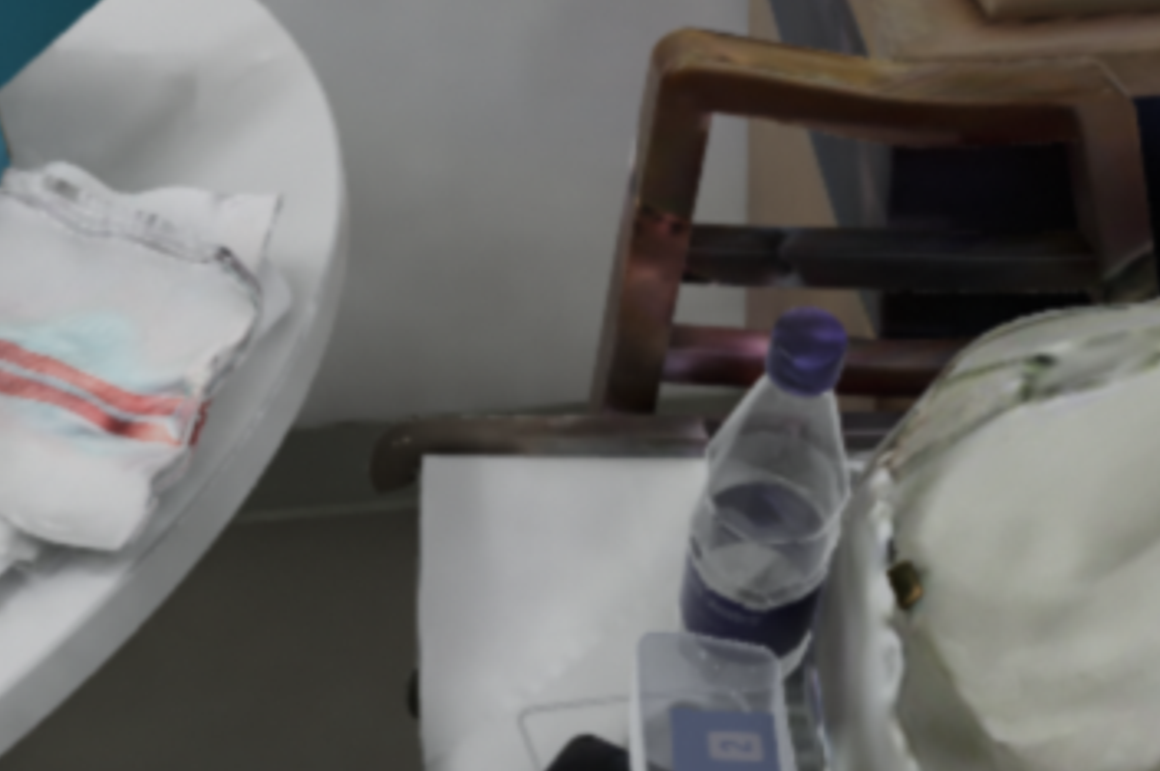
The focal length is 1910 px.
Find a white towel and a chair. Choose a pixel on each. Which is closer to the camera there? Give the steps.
White towel: pixel (97, 311), depth ≈ 75.3 cm
Chair: pixel (1052, 110), depth ≈ 92.9 cm
Comparison: 75.3 < 92.9
Closer to the camera: white towel
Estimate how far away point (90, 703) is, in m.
1.619
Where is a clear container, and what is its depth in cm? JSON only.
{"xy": [706, 749], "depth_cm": 74.8}
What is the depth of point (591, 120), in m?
1.614
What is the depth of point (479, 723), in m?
0.850
